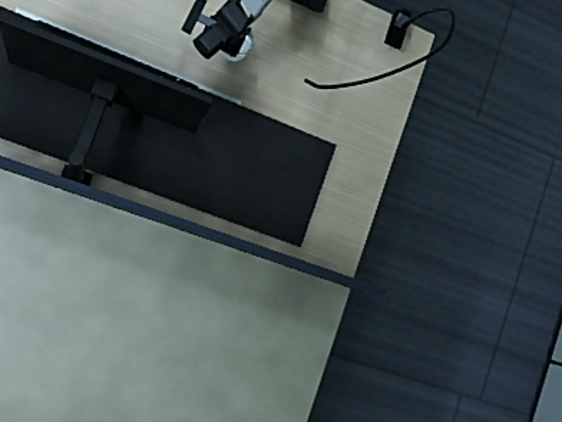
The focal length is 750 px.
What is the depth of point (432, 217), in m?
3.089
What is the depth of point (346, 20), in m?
2.198
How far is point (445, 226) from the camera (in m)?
3.107
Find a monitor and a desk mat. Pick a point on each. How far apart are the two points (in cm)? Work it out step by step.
Monitor: pixel (86, 62), depth: about 173.9 cm
Desk mat: pixel (273, 185), depth: about 212.9 cm
Gap in the image plane: about 47.3 cm
Depth gap = 212.9 - 173.9 = 39.0 cm
Straight-line distance = sqrt(gap in the image plane^2 + depth gap^2) = sqrt(47.3^2 + 39.0^2) = 61.3 cm
